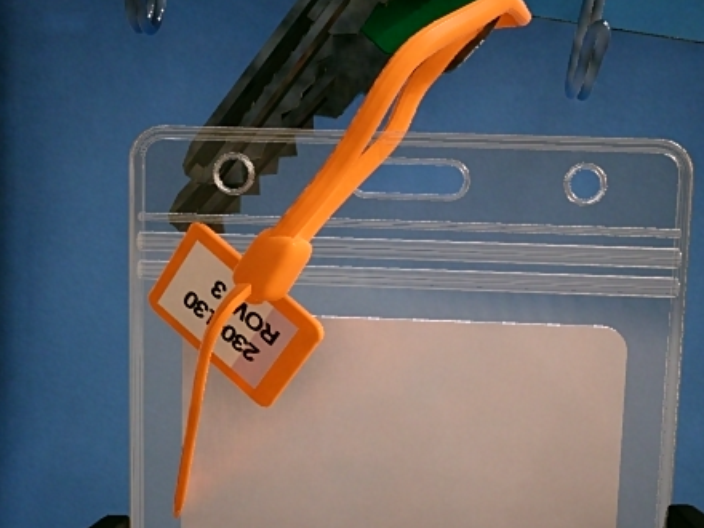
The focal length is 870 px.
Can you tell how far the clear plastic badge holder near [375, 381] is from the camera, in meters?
Approximately 0.105 m.
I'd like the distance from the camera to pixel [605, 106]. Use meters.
Approximately 0.180 m.
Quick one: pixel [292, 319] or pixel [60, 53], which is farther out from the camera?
Pixel [60, 53].
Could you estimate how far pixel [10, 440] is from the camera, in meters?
Approximately 0.227 m.
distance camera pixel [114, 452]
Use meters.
Approximately 0.224 m.
